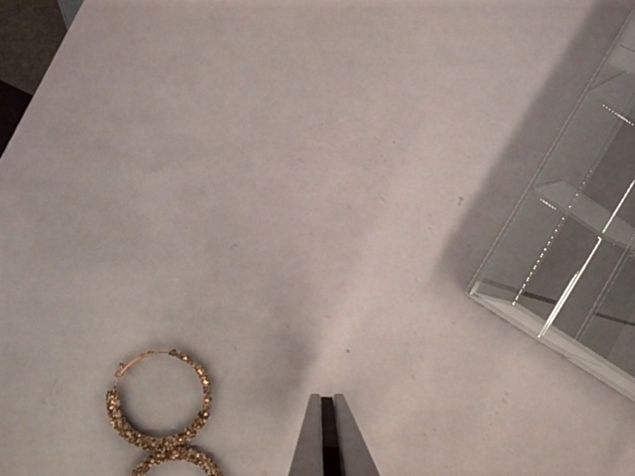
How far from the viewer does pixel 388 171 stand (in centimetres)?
20.0

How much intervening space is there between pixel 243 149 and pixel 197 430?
0.426 feet

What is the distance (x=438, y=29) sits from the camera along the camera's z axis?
20.2cm

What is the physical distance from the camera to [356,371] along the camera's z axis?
19.7 cm

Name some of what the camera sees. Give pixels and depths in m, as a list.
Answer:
- gold hoop earring (124, 426): 0.182 m

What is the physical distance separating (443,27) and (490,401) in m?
0.184

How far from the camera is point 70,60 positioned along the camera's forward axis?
0.189m

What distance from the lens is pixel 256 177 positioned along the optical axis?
7.68 inches

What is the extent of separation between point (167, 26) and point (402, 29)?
0.366 feet

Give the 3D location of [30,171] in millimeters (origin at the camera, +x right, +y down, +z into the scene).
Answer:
(-130, -30, 187)

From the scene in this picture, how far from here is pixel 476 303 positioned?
202 mm

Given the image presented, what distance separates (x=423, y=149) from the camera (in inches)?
7.93

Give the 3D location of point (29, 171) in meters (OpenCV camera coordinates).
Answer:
(-0.130, -0.030, 0.187)

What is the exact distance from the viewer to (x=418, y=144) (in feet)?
0.660

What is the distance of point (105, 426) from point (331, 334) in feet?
0.362
